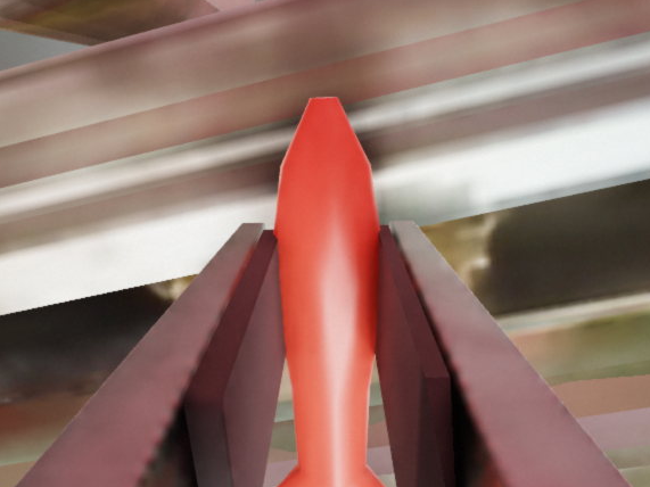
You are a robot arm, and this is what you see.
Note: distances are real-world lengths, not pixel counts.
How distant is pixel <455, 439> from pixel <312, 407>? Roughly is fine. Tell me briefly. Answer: 5 cm or so.
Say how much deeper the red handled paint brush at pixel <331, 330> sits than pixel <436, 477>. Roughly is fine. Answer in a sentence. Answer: The red handled paint brush at pixel <331, 330> is farther by 3 cm.
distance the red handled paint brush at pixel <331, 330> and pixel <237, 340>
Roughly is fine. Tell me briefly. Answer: Approximately 3 cm.
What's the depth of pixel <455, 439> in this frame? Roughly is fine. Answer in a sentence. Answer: The depth is 3 cm.
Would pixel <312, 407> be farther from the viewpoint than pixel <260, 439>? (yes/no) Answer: Yes.
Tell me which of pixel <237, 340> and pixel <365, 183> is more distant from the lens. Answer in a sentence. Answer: Pixel <365, 183> is more distant.
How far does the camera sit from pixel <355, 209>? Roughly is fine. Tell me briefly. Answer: Close to 6 cm.
